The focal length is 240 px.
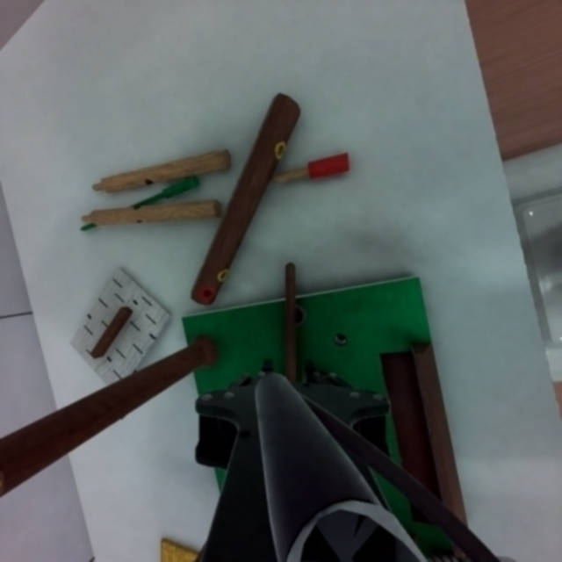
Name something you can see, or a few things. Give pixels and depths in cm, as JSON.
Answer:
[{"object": "prop", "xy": [291, 326], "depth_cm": 20.2}, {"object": "log", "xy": [259, 169], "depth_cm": 20.1}, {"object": "rafter", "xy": [153, 173], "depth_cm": 25.2}, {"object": "red block", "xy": [314, 166], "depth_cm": 19.4}, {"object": "square panel", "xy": [128, 307], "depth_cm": 28.7}, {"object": "green rod", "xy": [169, 192], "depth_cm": 25.1}]

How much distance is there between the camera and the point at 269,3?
208 mm

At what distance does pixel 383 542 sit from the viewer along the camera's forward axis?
14 millimetres

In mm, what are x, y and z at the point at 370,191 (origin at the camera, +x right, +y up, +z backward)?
(73, 73, -195)

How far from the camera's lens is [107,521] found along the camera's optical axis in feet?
1.176

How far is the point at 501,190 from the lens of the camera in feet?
0.544

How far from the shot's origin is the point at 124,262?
297 mm

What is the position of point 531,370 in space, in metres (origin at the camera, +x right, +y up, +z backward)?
(0.178, -0.063, -0.169)

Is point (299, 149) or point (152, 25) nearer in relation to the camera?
point (299, 149)

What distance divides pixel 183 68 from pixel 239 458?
0.333 meters

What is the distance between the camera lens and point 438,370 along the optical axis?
0.189 meters

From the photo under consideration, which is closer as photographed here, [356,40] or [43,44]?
[356,40]

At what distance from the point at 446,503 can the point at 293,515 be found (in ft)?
0.766

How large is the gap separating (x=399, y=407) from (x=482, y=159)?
0.646ft

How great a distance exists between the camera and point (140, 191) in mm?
277

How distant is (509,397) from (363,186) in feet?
0.632

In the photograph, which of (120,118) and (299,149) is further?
(120,118)

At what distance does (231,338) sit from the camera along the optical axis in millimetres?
236
